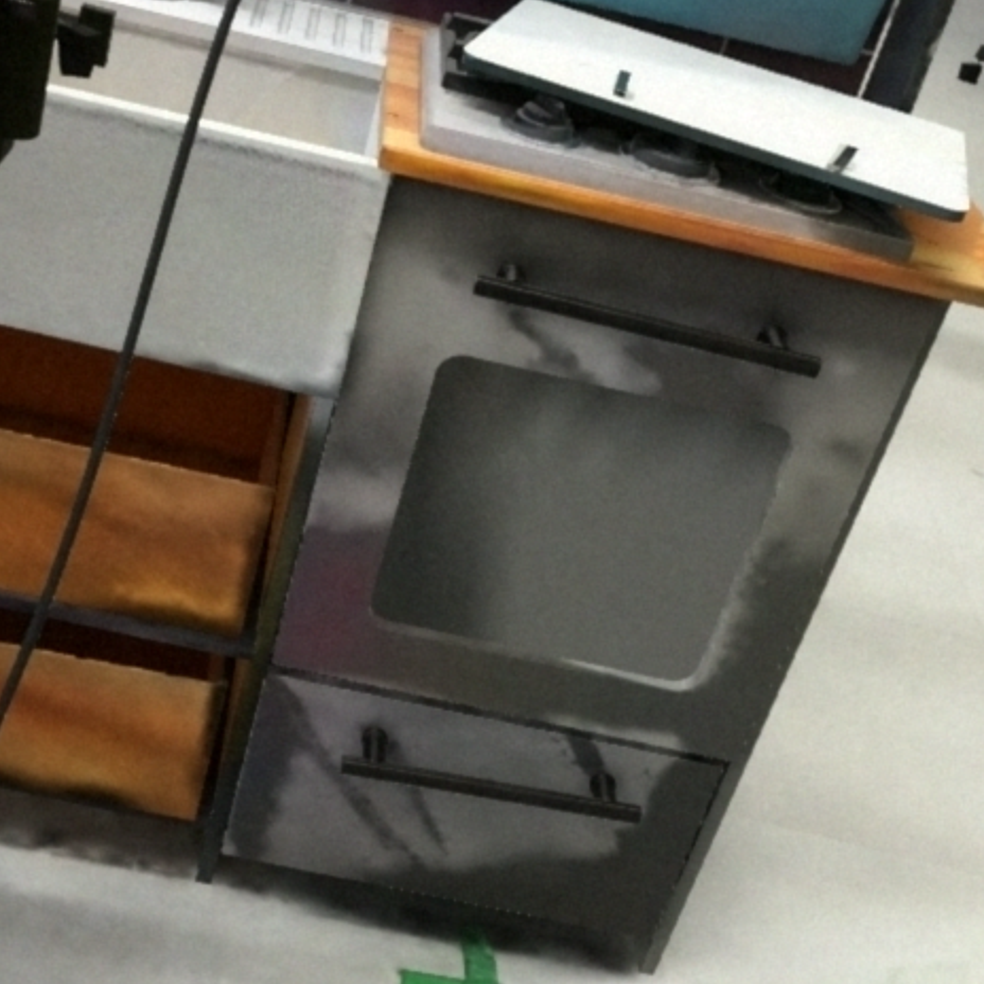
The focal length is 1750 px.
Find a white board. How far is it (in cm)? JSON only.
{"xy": [628, 68], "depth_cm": 106.9}
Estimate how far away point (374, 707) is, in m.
1.18
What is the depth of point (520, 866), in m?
1.24
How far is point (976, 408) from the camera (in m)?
2.40
